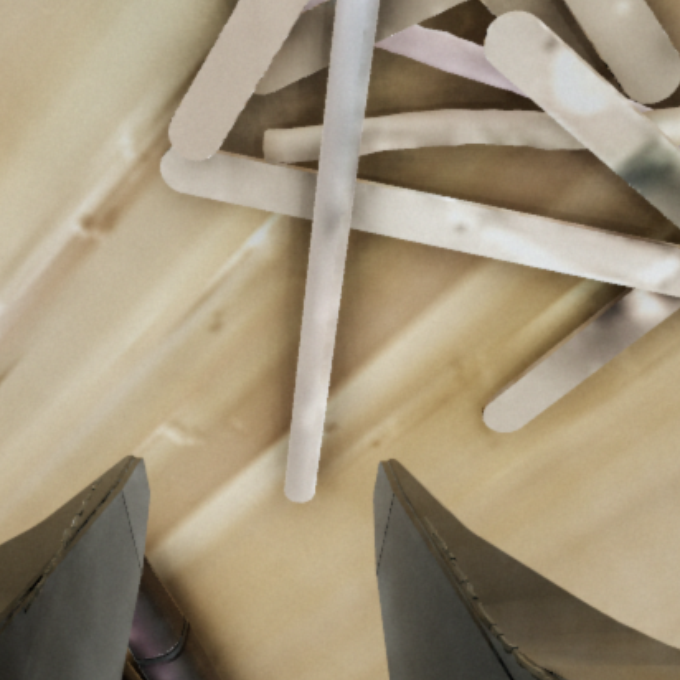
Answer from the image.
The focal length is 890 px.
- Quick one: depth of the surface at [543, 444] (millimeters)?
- I'd estimate 202 millimeters.
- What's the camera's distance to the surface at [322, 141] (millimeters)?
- 157 millimeters, roughly.
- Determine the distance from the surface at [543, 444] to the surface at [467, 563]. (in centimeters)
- It's about 11.0 centimeters.
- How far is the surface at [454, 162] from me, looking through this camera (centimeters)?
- The depth is 17.1 centimeters.
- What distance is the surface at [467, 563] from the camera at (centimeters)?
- The surface at [467, 563] sits about 9.7 centimeters away.
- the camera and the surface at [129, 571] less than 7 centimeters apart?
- no
